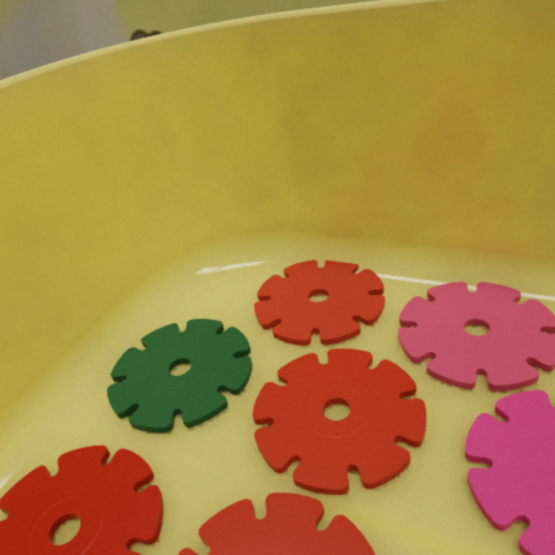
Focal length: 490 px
From where this photo was taken, how far away is the pink snowflake block at pixel [530, 326]? [mm]
Approx. 104 mm
How far away from the viewer does the dark green snowflake block at pixel [207, 376] sit? [mm]
Approx. 107 mm
What's the distance from my viewpoint to the surface at [89, 183]? [mm]
Approx. 118 mm
Is the camera more than 300 mm away from the surface at [150, 82]?
No
What's the camera's distance to the surface at [34, 346]? [mm]
Approx. 107 mm
Need depth of the surface at [332, 14] from the camera. [mm]
Approx. 111 mm
Depth reading at the surface at [61, 85]? [mm]
Approx. 111 mm
